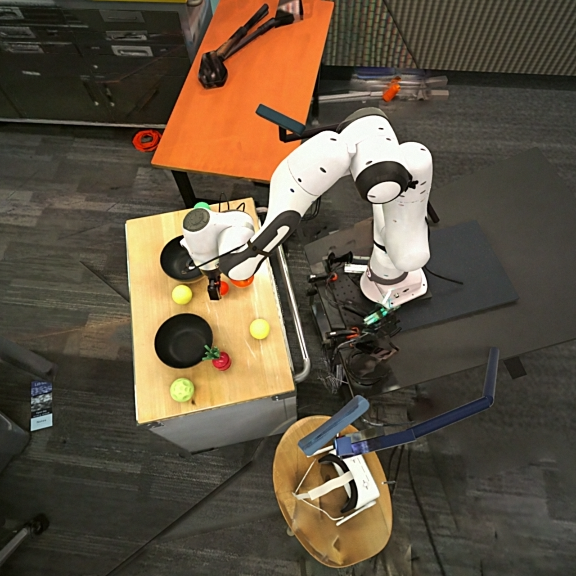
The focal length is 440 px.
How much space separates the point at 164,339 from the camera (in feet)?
4.33

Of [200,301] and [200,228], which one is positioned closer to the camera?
[200,228]

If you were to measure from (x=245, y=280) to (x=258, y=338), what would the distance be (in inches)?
7.53

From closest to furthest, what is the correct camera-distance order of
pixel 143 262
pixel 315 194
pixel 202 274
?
pixel 315 194 < pixel 202 274 < pixel 143 262

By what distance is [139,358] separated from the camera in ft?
4.34

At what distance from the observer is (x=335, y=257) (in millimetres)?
1613

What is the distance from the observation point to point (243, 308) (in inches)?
54.66

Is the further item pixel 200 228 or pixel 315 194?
pixel 200 228

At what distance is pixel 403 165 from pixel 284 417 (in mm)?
1044

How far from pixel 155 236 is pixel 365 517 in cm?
109.0

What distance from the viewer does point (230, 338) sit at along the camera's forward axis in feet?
4.41

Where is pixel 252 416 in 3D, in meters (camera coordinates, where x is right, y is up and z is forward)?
(-0.120, -0.433, 1.483)

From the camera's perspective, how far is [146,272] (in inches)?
57.24

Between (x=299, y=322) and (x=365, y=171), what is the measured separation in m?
0.62

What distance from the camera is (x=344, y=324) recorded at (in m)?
1.51

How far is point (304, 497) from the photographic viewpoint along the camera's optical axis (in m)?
1.14

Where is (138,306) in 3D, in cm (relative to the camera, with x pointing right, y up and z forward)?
(-47.3, -5.8, 140.0)

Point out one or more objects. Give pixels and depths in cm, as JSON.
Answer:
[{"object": "black bowl", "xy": [179, 344], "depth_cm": 133.6}, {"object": "pale green dimpled ball", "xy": [181, 391], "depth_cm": 121.2}, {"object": "vr headset", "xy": [362, 476], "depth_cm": 118.6}]
